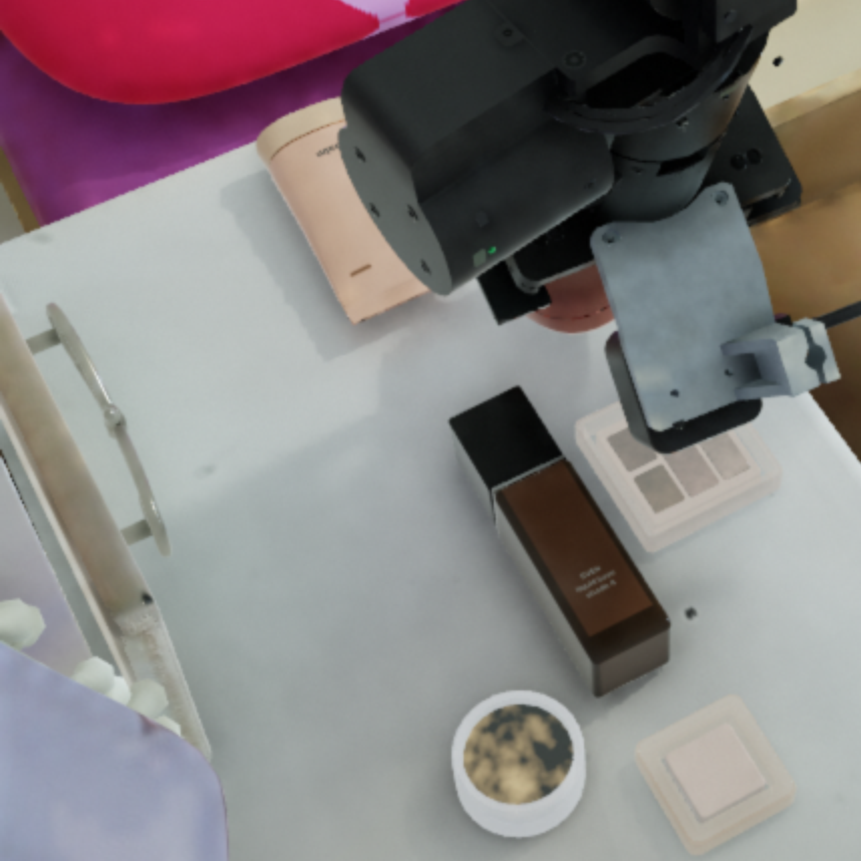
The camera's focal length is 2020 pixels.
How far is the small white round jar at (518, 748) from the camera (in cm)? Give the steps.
True size ≈ 4.8 cm
Edges: (518, 690), (518, 836)
Size in the image = 836 - 690 = 146 px
Distance = focal length × true size / size in the image = 2020 × 4.8 / 146 = 66.4 cm
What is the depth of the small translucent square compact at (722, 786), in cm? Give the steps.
True size ≈ 4.3 cm
Edges: (684, 717), (746, 829)
Size in the image = √((746 - 684)² + (829 - 717)²) = 128 px
Distance = focal length × true size / size in the image = 2020 × 4.3 / 128 = 67.9 cm
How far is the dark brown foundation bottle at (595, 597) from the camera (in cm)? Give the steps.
True size ≈ 8.4 cm
Edges: (522, 473), (642, 675)
Size in the image = √((642 - 522)² + (675 - 473)²) = 235 px
Distance = focal length × true size / size in the image = 2020 × 8.4 / 235 = 72.2 cm
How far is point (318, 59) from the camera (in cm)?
119.4
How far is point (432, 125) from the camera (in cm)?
54.0
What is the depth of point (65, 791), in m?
0.517
